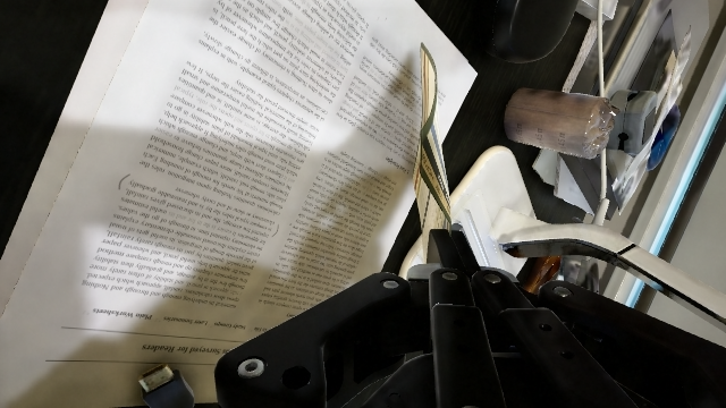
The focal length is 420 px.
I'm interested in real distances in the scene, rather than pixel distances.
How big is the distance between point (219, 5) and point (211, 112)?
0.164ft

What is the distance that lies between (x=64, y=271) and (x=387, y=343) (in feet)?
0.508

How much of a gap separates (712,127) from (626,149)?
0.442 m

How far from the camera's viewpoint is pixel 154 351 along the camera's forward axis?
0.224m

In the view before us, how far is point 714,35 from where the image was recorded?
2.158 feet

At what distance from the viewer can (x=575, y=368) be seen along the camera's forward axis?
0.272ft

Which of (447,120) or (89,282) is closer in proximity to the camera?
(89,282)

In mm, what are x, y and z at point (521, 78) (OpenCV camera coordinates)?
(144, -114, 377)

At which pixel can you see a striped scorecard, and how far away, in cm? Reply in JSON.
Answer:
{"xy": [435, 194], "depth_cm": 15.1}

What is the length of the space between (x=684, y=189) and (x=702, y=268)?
14.6cm

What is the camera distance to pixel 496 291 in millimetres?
118

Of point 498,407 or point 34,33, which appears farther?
point 34,33

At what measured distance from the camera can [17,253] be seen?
0.174 m

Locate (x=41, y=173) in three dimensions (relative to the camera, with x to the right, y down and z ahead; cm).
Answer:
(-13.2, -1.2, 17.1)

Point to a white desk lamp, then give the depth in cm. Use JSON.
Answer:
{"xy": [596, 239], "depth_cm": 33.8}

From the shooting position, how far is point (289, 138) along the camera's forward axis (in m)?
0.240

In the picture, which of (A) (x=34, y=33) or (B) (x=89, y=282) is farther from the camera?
(B) (x=89, y=282)

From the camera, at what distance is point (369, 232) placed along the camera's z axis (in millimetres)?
306

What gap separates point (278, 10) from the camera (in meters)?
0.213

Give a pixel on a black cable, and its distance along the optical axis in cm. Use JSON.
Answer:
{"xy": [157, 379], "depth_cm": 22.1}
